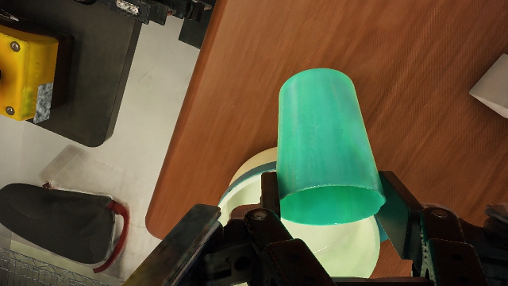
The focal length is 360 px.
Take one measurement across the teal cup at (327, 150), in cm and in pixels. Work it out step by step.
Physical size ~ 7.7 cm
Edge pixels: (319, 68), (335, 224)
Apparent size = sqrt((335 - 319)**2 + (224 - 68)**2) = 157 px
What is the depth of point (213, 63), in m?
0.283
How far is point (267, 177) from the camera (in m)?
0.156
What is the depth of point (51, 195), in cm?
123.2
